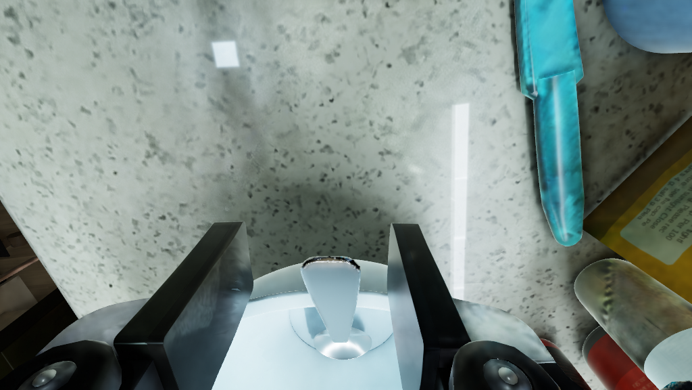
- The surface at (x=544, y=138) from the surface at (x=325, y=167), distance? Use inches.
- Around 4 in.
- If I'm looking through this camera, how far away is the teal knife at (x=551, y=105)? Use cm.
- Around 14 cm.
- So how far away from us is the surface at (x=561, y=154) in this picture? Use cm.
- Around 15 cm.
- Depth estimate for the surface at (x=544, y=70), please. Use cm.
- Around 13 cm.
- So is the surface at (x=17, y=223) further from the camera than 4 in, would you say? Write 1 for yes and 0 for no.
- 1
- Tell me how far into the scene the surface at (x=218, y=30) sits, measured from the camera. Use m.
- Around 0.14 m.
